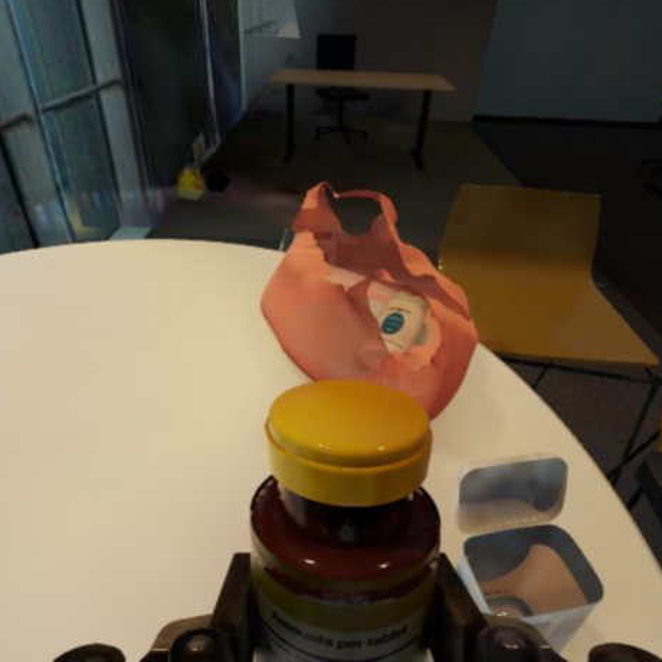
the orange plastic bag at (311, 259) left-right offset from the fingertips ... left: 0.6 cm
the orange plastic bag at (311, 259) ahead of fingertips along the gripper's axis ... 29.6 cm
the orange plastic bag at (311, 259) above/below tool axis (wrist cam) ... up: 14.1 cm
